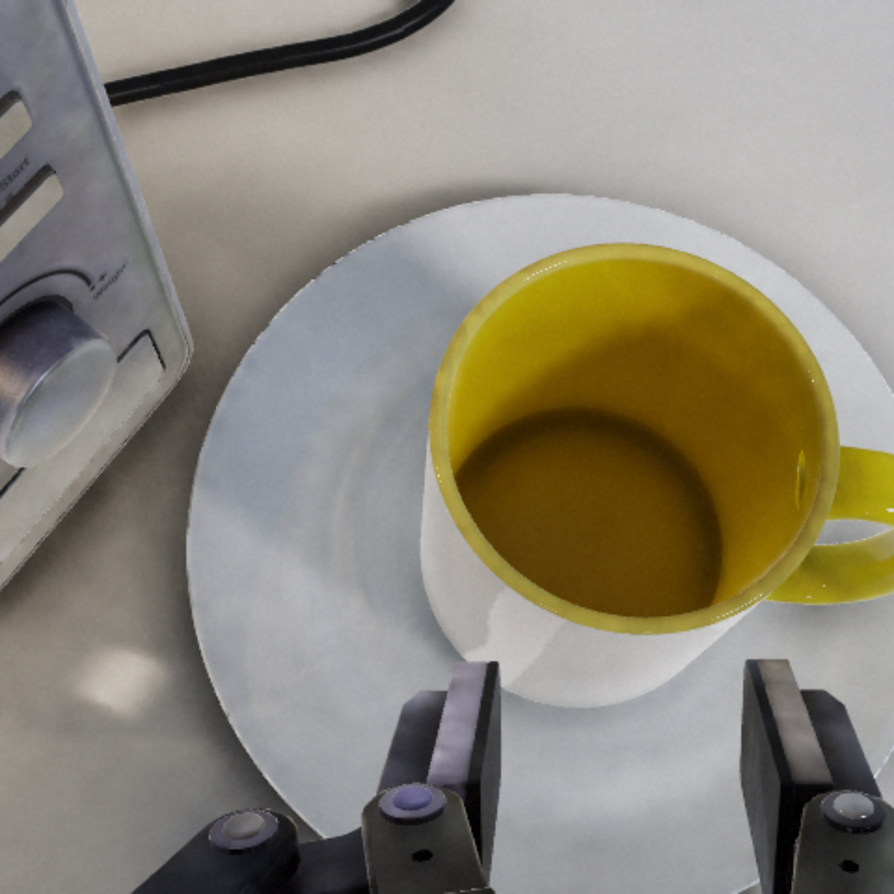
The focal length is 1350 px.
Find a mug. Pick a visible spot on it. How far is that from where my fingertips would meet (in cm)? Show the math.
Where the fingertips would meet: pixel (620, 716), depth ≈ 20.5 cm
Mug: pixel (654, 528), depth ≈ 34.9 cm
Forward = object depth − fingertip depth = 34.9 − 20.5 = 14.4 cm
Right of the fingertips ≈ 1.3 cm
Down from the fingertips ≈ -2.0 cm
Distance = √(forward² + right² + down²) = √(14.4² + 1.3² + (-2.0)²) = 14.6 cm
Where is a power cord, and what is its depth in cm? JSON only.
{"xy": [313, 53], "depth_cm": 38.7}
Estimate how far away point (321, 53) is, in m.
0.388
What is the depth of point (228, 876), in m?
0.145
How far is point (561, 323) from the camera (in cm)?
29.8
